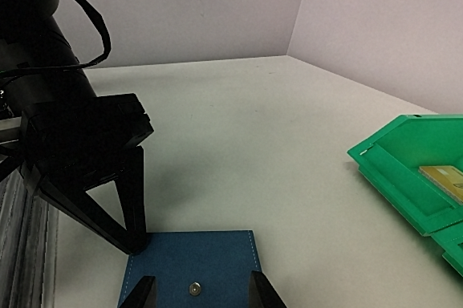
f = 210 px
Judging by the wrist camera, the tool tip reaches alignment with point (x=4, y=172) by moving up.
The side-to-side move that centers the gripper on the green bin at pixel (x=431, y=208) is 8.4 inches to the right.
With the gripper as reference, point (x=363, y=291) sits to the right.
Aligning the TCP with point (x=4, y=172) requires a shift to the left.
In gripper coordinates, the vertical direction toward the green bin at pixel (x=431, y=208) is down.
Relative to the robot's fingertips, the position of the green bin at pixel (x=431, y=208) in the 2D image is higher.
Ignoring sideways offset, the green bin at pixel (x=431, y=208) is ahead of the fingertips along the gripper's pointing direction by 3.5 inches.
